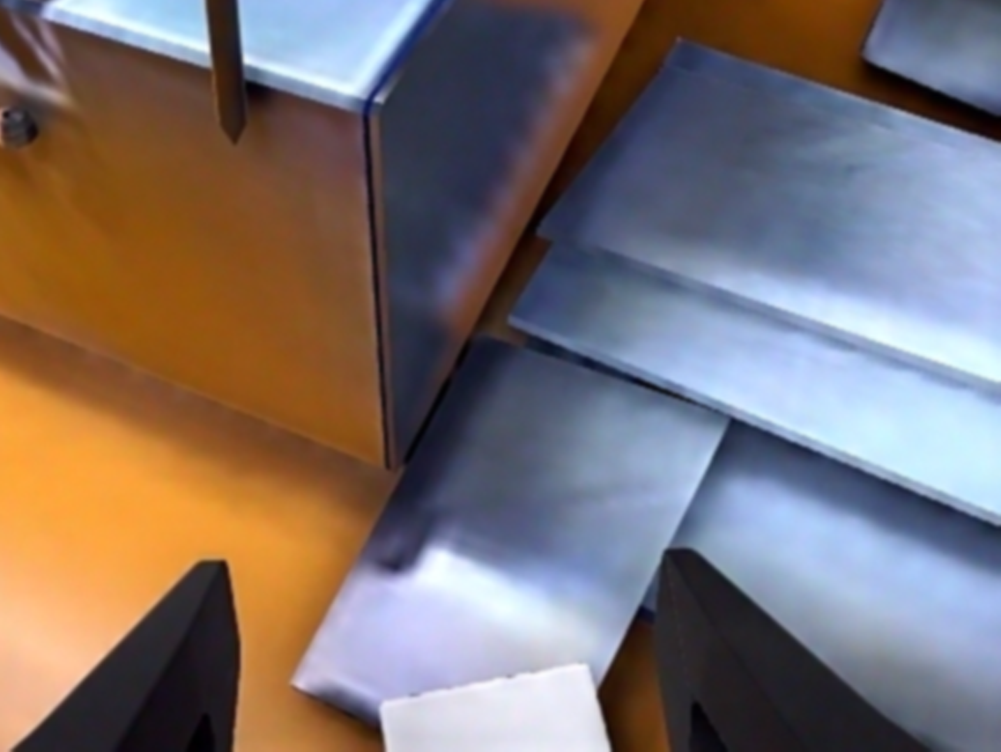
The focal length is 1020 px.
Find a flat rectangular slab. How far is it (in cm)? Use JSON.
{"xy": [449, 595], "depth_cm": 14.2}
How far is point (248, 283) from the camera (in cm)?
13.1
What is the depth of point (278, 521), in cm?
15.8
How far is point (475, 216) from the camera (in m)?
0.14
